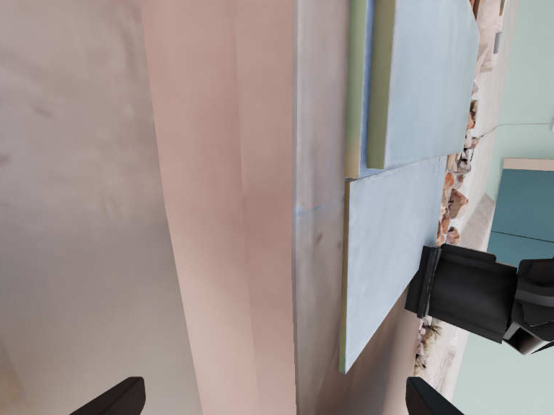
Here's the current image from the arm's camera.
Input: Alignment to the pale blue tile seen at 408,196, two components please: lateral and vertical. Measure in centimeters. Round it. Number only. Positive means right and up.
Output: +8, +6
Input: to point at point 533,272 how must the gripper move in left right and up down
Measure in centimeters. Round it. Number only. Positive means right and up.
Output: +17, +0
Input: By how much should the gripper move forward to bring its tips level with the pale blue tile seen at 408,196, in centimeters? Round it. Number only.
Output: 9
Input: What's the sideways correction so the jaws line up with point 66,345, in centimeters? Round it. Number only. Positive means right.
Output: -15
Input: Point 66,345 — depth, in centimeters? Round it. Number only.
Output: 17
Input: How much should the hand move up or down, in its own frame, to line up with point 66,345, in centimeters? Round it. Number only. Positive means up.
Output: -4
